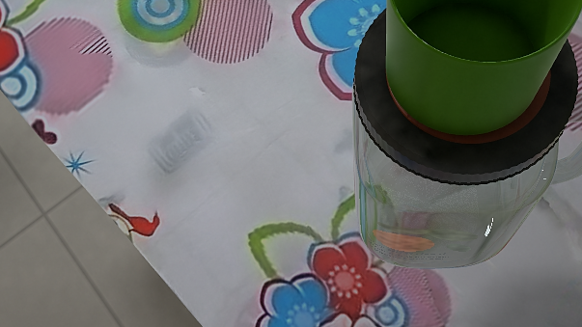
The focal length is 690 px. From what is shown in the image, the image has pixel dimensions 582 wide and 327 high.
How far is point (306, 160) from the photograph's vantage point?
0.38m

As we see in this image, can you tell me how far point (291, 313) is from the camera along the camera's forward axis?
0.35 metres

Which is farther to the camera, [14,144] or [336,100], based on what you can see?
[14,144]

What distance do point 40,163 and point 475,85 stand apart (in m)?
1.14

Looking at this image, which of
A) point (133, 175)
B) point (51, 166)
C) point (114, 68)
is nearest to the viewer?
point (133, 175)

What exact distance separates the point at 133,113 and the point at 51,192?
0.86m

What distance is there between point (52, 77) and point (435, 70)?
29.0cm

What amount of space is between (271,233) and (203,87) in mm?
97

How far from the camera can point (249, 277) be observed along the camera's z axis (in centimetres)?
35.6

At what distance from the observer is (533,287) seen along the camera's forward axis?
34.0 centimetres

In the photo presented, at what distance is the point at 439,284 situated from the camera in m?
0.34

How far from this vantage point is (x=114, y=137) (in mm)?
394

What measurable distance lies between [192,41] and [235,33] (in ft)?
0.09

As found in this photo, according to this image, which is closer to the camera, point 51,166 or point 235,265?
point 235,265

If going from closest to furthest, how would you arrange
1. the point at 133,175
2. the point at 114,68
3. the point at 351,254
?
the point at 351,254
the point at 133,175
the point at 114,68

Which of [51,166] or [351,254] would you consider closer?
[351,254]

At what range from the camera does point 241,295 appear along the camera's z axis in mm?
353

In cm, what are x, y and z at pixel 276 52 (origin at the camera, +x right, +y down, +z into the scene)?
(-0.8, -6.4, 40.3)

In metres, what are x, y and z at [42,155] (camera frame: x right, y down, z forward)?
(-0.435, -0.014, 1.217)

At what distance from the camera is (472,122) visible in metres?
0.21

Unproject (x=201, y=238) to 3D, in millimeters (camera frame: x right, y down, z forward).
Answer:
(-47, 40, 366)

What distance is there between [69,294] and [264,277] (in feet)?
2.80

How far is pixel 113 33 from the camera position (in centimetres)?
42.0
